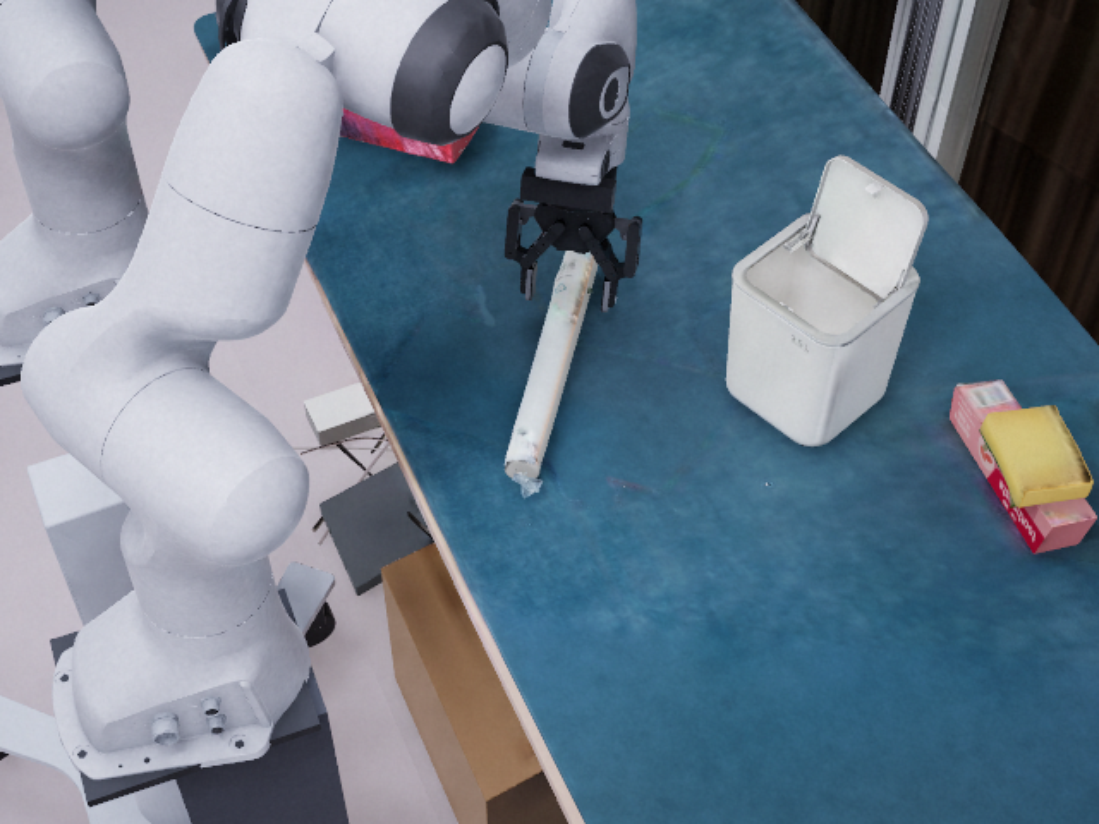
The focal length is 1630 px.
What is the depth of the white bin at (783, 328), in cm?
160.1
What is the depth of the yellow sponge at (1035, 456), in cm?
161.3
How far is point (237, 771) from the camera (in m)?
1.45
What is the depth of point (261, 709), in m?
1.38
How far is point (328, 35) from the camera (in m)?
1.10
